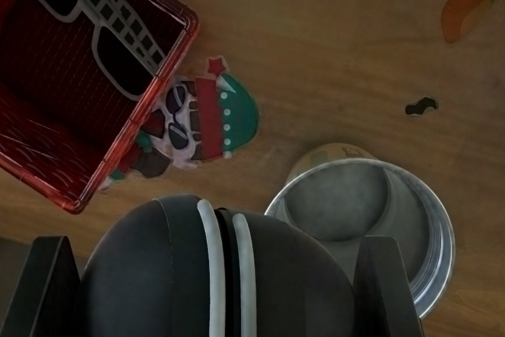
To be in line with the sunglasses near (119,49), the fingertips should slide 7 centimeters to the left.
The lateral shift required before the jaws line up with the surface at (74,162) is 10 centimeters to the left.
The forward offset of the sunglasses near (119,49) from the gripper's fingertips along the gripper's axis is 24 centimeters.
Depth-wise, along the approach, the surface at (74,162) lies in front of the fingers by 21 centimeters.
